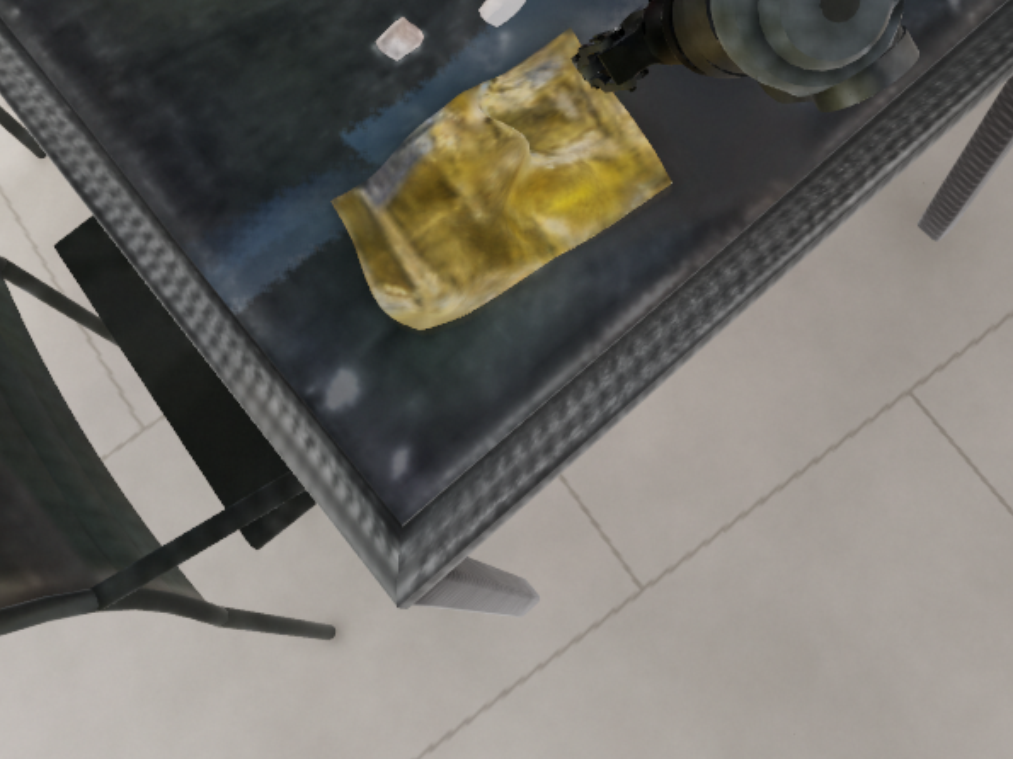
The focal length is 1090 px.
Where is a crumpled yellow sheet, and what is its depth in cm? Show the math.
Pixel: (423, 227)
Edge pixels: (362, 266), (622, 105)
Size in the image = √((622 - 362)² + (266 - 105)²) = 306 px
Actual size ≈ 24.5 cm
Distance from the camera = focal length × actual size / size in the image = 1090 × 24.5 / 306 = 87.3 cm
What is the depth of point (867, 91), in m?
0.546
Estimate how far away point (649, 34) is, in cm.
69.3
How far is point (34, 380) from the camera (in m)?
1.139
